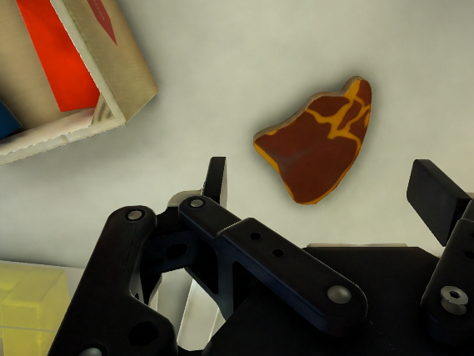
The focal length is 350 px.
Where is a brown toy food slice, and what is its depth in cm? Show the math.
Pixel: (319, 146)
Endpoints: (278, 174), (371, 104)
Size in the image = √((371 - 278)² + (174 - 104)²) = 116 px
Actual size ≈ 7.4 cm
Distance = focal length · actual size / size in the image = 350 · 7.4 / 116 = 22.3 cm
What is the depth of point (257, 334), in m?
0.07
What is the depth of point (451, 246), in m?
0.09
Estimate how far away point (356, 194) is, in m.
0.26
